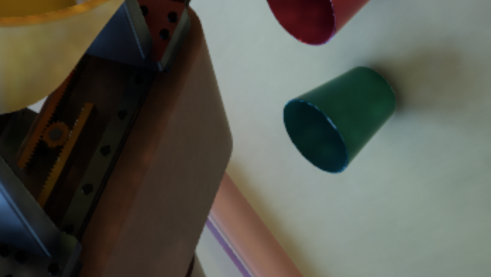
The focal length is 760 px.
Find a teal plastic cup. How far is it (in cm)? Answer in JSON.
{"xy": [326, 109], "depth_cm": 63.5}
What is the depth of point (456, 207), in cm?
68.6
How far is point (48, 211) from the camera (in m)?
0.257
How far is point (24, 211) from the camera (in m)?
0.212
